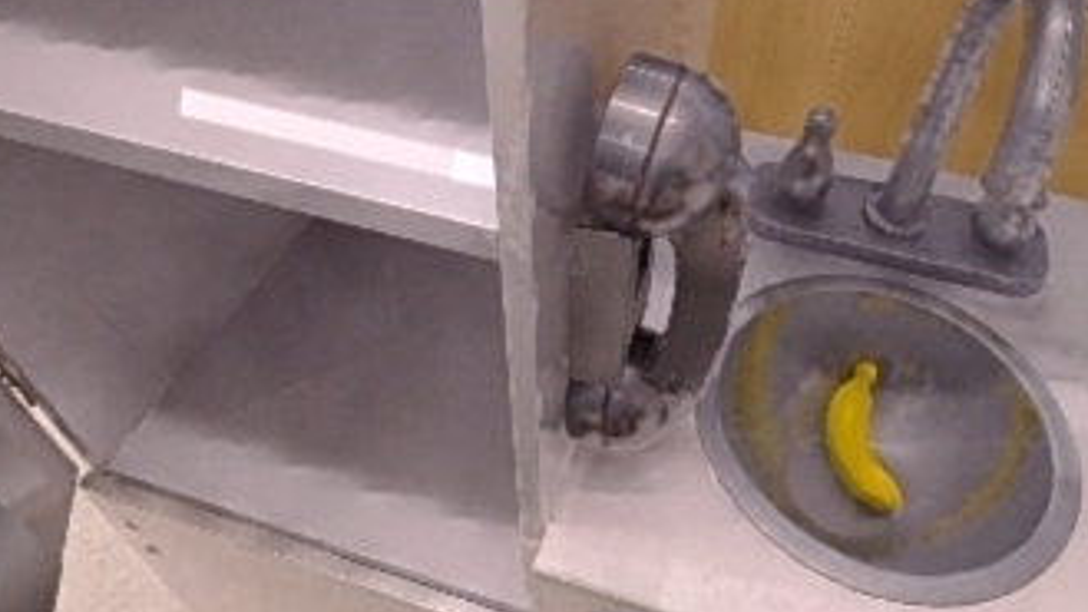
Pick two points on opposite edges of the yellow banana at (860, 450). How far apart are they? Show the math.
True size ≈ 5.8 cm
Endpoints: (847, 384), (871, 505)
Size in the image = √((871 - 847)² + (505 - 384)²) = 123 px
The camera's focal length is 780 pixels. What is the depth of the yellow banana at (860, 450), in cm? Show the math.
Depth = focal length · true size / size in the image = 780 · 5.8 / 123 = 36.8 cm
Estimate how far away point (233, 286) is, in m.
0.45
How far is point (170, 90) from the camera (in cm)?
21.3
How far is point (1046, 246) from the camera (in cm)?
39.0
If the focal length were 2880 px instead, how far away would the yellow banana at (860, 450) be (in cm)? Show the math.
Depth = focal length · true size / size in the image = 2880 · 5.8 / 123 = 135.8 cm
